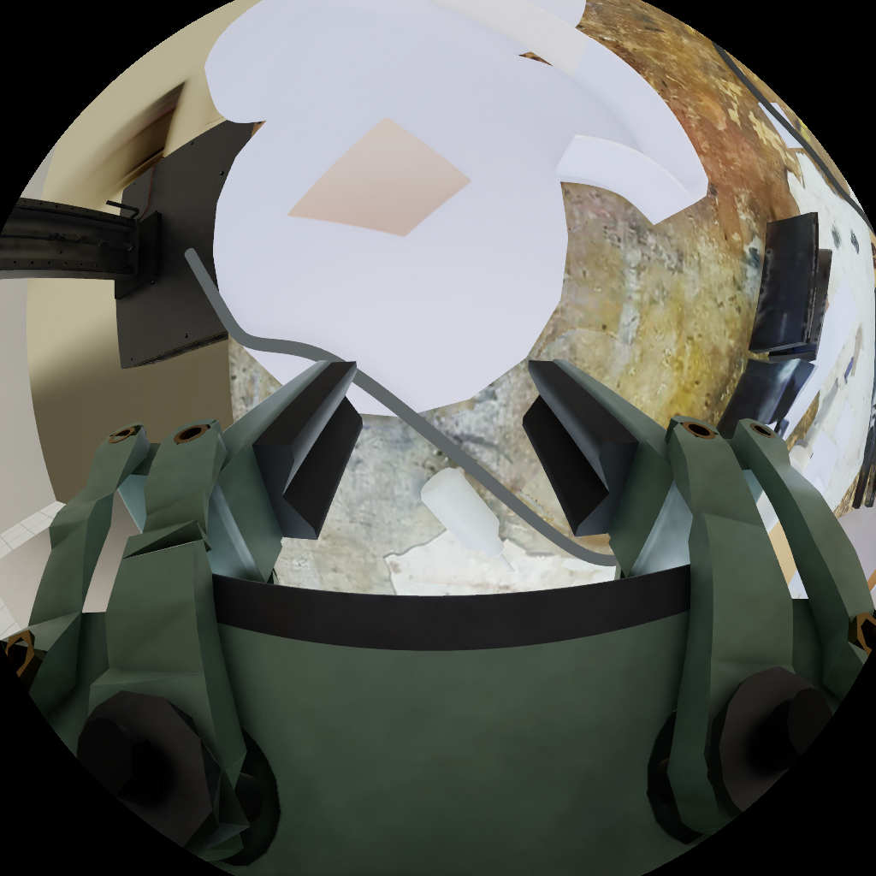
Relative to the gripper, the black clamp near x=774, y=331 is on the right.
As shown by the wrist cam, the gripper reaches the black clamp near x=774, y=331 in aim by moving up.
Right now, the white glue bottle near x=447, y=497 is 87 mm from the gripper tips.
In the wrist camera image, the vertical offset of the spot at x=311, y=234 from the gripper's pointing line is 64 mm up.
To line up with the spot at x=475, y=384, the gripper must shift right.
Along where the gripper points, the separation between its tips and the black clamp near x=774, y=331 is 53 mm.
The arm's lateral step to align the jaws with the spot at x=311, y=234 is 75 mm to the left.
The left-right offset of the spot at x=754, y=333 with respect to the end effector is 226 mm to the right.
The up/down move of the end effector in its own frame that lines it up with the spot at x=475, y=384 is 25 mm down.
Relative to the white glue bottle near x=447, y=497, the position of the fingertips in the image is higher.
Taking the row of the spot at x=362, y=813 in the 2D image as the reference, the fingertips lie above it.
